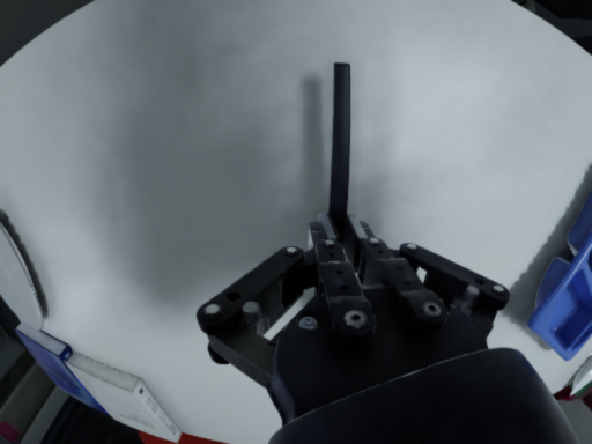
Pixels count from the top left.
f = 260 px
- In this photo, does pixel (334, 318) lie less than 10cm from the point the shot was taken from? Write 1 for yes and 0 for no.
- 1
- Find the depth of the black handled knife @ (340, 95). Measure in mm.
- 129mm
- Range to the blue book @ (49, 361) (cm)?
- 30.7cm
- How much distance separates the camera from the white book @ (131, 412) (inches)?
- 12.9in
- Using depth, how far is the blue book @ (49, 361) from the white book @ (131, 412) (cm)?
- 22.2cm
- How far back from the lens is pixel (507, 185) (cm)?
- 16.9cm
